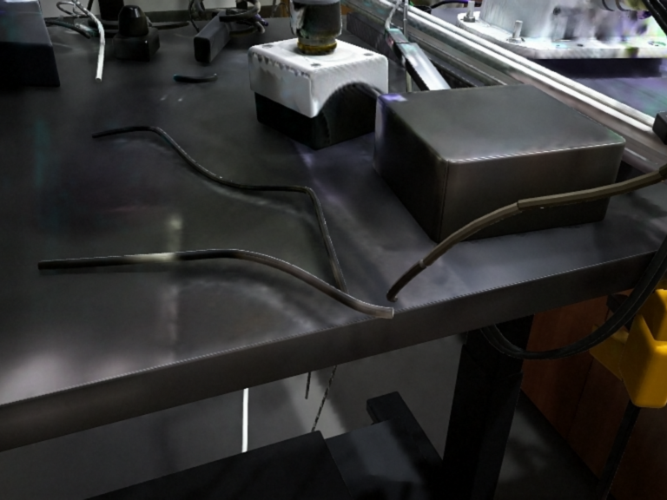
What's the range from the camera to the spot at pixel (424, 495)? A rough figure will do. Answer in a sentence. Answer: The camera is separated from the spot at pixel (424, 495) by 1.05 metres.
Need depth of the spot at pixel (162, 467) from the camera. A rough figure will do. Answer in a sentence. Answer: The depth of the spot at pixel (162, 467) is 1.23 metres.
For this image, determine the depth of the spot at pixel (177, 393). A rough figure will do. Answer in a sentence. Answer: The camera is separated from the spot at pixel (177, 393) by 0.28 metres.
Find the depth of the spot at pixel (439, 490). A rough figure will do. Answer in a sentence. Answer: The spot at pixel (439, 490) is at a depth of 1.02 metres.
